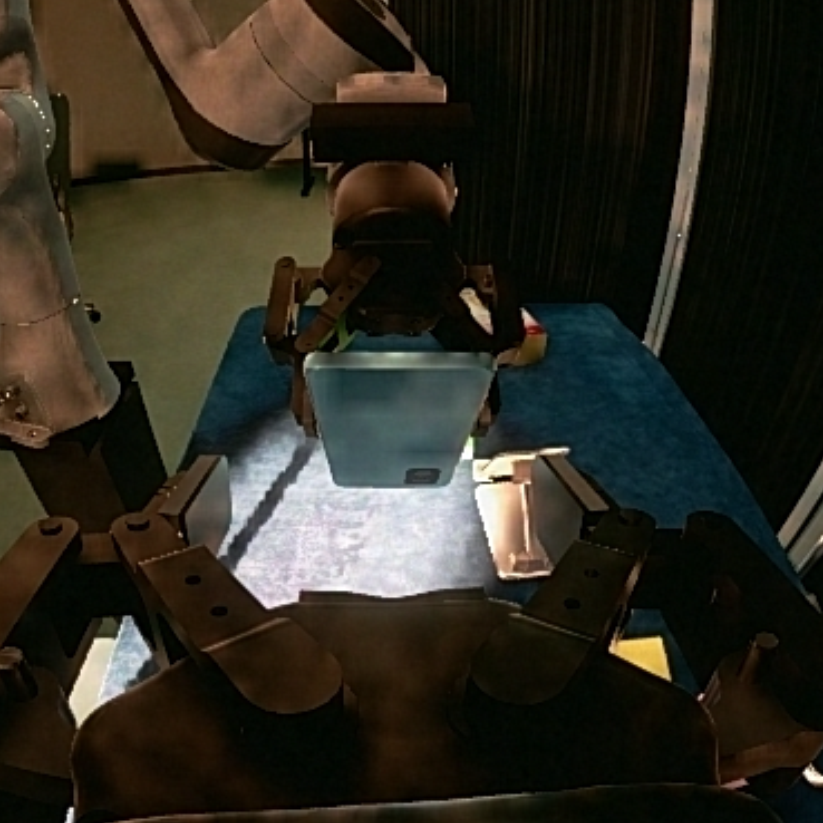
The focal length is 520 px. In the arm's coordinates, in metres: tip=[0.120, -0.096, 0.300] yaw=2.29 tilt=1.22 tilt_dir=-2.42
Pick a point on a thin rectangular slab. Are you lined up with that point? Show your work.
Thin rectangular slab: at (395, 444)
Where the gripper would land if lowered straight down: (375, 740)
Error right in the picture: about 0.011 m
Error up in the picture: about 0.096 m
Picture right, in the arm's axes = (cos(yaw), sin(yaw)) = (cos(2.29), sin(2.29)) = (-0.659, 0.752)
Picture up, in the arm's axes = (-sin(yaw), cos(yaw)) = (-0.752, -0.659)
Move = error right * picture right + error up * picture up = 0.011 * (-0.659, 0.752) + 0.096 * (-0.752, -0.659) = (-0.079, -0.055) m
Target = tip + move = (0.120, -0.096) + (-0.079, -0.055) = (0.041, -0.151) m
Distance to move = sqrt((-0.079)^2 + (-0.055)^2) = 0.096 m
Lined up (within 0.02 m)? 0.096 >= 0.02, so no
